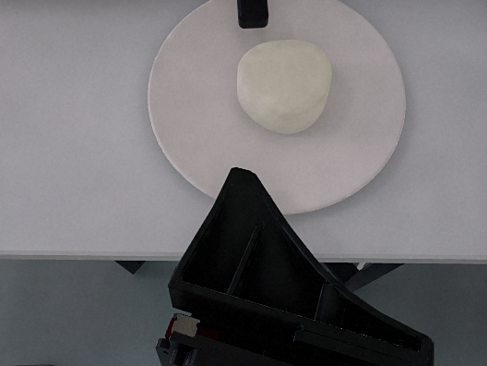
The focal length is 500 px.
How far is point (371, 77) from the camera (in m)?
0.315
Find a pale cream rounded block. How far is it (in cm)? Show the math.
Position in the image: (267, 77)
Edges: (284, 39), (284, 134)
Size in pixels = 134 − 39 = 95 px
Actual size ≈ 5.6 cm
Distance = focal length × actual size / size in pixels = 500 × 5.6 / 95 = 29.5 cm
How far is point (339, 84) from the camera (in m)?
0.319
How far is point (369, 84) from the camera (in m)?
0.313
